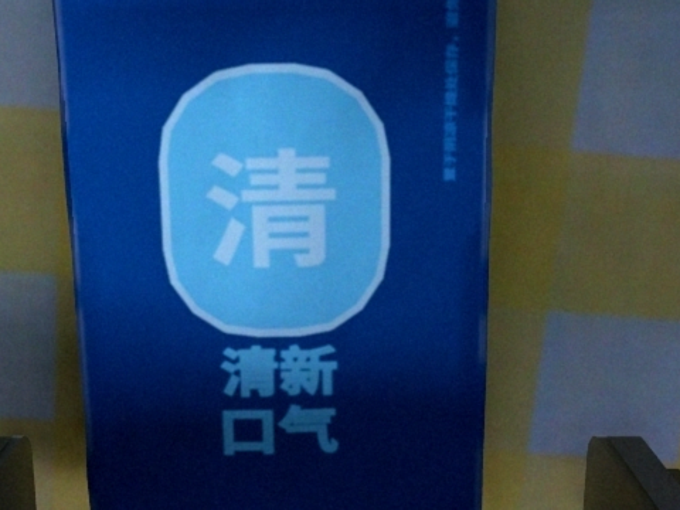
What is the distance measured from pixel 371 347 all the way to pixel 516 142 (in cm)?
5.4

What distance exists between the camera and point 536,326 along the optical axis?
16.7cm

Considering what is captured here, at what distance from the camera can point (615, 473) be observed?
13.4 centimetres

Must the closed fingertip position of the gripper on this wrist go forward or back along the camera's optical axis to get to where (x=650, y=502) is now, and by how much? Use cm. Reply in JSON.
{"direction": "back", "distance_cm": 3.0}

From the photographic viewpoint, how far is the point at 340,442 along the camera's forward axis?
125 millimetres

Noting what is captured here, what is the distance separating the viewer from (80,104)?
0.114 m

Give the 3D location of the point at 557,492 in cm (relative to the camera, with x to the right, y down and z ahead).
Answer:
(3.9, 4.3, 17.4)

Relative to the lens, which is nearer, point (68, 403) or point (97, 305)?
point (97, 305)

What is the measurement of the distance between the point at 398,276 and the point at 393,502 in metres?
0.031

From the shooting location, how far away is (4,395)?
0.544ft

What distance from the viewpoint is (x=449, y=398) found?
12.5cm

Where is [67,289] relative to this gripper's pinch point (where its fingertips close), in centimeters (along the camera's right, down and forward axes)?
(-4.2, -3.0, 0.8)

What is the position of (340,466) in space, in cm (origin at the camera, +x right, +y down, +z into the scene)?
(0.0, 2.8, 12.6)

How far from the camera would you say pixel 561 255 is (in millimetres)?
164

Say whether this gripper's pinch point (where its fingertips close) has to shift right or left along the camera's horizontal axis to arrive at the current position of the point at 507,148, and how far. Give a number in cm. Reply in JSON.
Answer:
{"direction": "right", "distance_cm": 3.3}

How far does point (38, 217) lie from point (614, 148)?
9.7 centimetres

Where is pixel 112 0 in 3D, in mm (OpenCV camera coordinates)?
(-27, -30, 111)

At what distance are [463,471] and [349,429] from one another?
17 mm

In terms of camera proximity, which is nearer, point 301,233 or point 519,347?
point 301,233

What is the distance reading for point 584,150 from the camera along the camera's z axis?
16.0 cm

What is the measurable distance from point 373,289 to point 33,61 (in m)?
0.072

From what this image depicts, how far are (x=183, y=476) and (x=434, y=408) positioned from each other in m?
0.034

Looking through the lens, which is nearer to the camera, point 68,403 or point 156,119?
point 156,119

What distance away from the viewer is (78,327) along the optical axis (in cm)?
12.1

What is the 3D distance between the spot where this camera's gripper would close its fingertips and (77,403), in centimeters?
4.4
